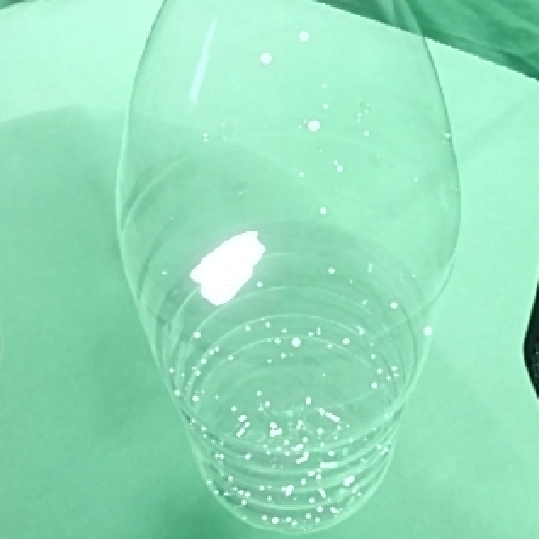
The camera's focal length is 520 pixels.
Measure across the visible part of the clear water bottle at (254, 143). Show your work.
True span ≈ 4.4 cm
Edge pixels: (122, 143), (452, 143)
Span in pixels = 452 − 122 = 330 px
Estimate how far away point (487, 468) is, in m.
0.15
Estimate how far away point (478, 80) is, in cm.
37.6
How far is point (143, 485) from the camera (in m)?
0.15
